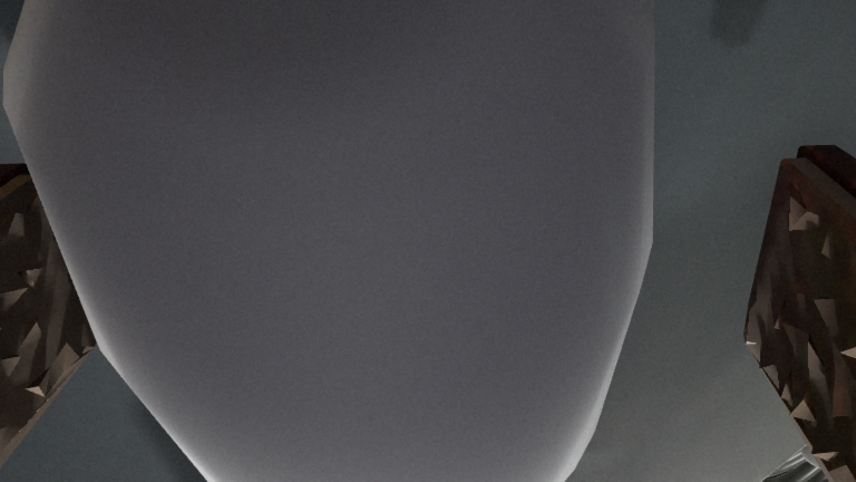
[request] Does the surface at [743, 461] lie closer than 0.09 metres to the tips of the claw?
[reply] No
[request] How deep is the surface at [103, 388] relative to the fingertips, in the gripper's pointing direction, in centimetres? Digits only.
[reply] 3.2
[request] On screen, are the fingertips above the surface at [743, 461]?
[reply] Yes
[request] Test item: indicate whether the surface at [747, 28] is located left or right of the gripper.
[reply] right
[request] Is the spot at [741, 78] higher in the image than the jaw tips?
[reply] Yes
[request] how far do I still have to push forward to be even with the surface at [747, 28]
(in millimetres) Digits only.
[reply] 28
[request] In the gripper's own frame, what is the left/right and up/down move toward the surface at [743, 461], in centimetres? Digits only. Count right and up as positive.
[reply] (8.7, -10.7)
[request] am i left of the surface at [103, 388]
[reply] No
